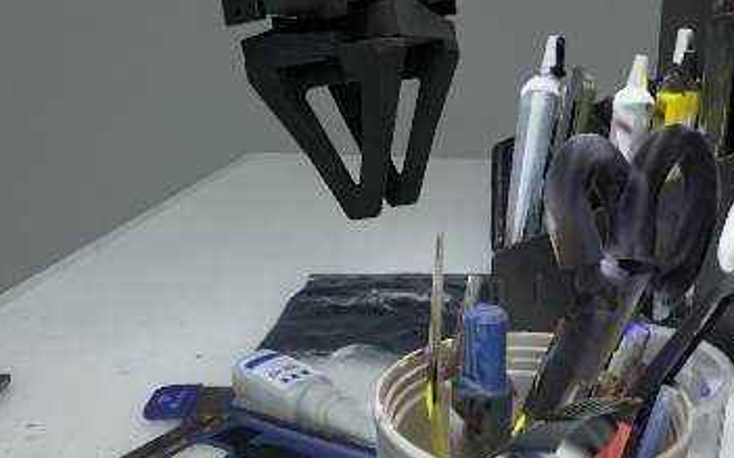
Is it more than 110 centimetres from the camera to the white bottle at [270, 383]? True or false?
False.
Kindly provide the distance between the surface at [584, 304] and the white bottle at [270, 383]. (in centimetres)
Approximately 24.7 centimetres.
the surface at [254, 396] or the surface at [657, 164] nearer to camera
The surface at [657, 164].
distance from camera to the black scissors at [613, 289] in centimetres?
Approximately 24.3 centimetres.
Which is nearer in depth, the surface at [256, 78] or the surface at [584, 304]?
The surface at [584, 304].
The surface at [701, 237] is how far from the camera in centimetres?
Approximately 25.6 centimetres.
How far does the surface at [371, 159] lie from the point of view of this shot in centimetres?
Approximately 34.8 centimetres.
